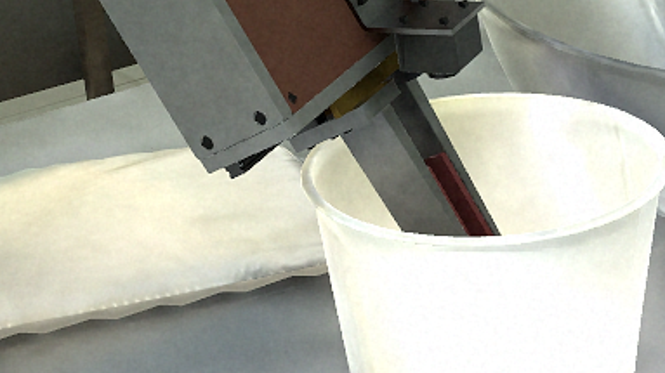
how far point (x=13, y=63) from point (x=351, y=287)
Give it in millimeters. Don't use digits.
one thousand seven hundred thirty-one millimetres
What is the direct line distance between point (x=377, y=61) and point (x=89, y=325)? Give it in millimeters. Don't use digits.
two hundred seventeen millimetres
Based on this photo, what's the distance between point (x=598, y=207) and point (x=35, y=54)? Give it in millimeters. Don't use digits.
one thousand six hundred ninety-nine millimetres
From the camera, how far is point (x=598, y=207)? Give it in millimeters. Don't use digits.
seven hundred sixty-eight millimetres
